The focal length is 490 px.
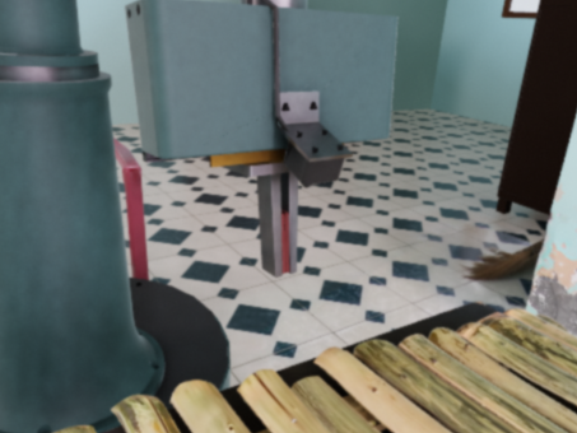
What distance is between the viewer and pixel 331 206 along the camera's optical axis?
218.1cm

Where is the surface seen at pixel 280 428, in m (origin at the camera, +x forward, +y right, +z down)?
(0.283, -0.004, 0.121)

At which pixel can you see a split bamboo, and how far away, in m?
[512,422], 0.299 m

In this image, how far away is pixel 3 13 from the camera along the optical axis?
0.479 m

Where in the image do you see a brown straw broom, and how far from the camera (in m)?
(491, 265), 1.684 m

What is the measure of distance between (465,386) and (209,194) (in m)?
1.981

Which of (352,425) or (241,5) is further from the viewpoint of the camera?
(352,425)

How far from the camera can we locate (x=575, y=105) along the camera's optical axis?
187.3cm

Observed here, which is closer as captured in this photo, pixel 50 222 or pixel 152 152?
pixel 152 152

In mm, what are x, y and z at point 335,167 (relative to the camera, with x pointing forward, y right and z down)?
(259, 25, -26)

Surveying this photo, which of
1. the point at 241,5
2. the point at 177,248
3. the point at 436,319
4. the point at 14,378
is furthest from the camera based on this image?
the point at 177,248

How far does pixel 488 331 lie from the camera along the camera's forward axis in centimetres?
39.0

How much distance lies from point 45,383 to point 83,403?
50 mm

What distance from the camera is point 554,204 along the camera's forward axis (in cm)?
106.2

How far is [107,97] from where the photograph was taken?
0.567 metres

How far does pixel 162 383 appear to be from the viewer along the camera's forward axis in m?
0.694

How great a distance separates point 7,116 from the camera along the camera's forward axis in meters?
0.489

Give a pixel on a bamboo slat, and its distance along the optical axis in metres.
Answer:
(198, 400), 0.298 metres

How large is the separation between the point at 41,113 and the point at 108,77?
0.312 feet

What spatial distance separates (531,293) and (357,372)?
971 mm
